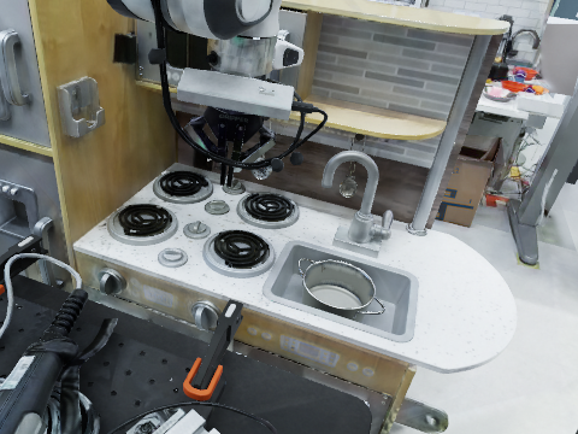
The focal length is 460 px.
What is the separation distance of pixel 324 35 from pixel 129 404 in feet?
2.32

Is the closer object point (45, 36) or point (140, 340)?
point (140, 340)

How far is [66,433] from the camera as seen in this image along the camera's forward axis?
32.6 centimetres

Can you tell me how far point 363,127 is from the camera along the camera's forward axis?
0.79 m

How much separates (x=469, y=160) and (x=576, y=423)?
1.05 meters

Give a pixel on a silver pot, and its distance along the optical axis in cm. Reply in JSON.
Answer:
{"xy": [338, 299], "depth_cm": 88.0}

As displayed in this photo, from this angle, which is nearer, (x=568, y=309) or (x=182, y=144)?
(x=182, y=144)

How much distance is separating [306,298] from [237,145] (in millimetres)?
316

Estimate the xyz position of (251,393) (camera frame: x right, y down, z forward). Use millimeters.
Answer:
(-37, 172, 446)

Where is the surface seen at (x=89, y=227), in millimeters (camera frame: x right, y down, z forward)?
(-377, 19, 840)

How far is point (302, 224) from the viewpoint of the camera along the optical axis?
3.157 feet

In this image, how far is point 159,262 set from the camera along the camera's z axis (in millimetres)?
794

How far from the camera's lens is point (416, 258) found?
91.7cm

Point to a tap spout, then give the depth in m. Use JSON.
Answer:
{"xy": [344, 154], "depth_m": 0.827}

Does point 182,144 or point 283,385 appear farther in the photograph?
point 182,144

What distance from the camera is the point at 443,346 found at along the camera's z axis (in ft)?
2.40

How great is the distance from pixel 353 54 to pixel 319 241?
14.11 inches

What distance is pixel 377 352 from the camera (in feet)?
2.36

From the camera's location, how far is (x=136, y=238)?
82.6 centimetres
